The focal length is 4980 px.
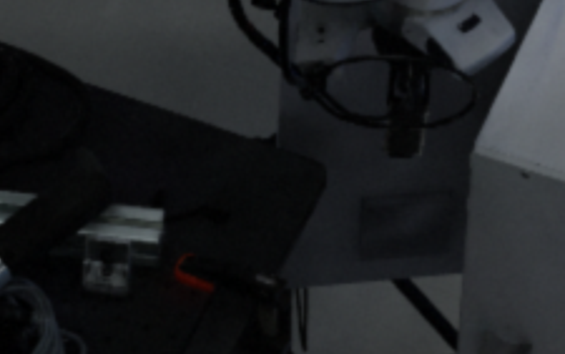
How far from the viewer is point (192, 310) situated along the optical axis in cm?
438.4

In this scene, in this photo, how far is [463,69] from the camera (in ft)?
13.623

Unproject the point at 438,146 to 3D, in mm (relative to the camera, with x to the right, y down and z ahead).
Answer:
(147, -28, 4697)

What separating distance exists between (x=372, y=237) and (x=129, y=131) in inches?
13.74

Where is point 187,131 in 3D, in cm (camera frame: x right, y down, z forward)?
(-8.7, -4.1, 452.7)

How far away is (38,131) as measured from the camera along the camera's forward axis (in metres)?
4.523

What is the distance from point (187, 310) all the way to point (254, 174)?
175mm

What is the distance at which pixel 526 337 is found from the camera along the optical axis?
452.4 centimetres

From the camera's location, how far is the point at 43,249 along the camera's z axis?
4362 mm

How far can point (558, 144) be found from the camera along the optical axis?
4362 mm

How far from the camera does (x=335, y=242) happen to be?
4.791 metres

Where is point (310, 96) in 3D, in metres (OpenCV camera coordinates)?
(0.023, -0.067, 4.151)

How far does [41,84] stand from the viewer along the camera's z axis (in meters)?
4.559

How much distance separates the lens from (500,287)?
448.2cm
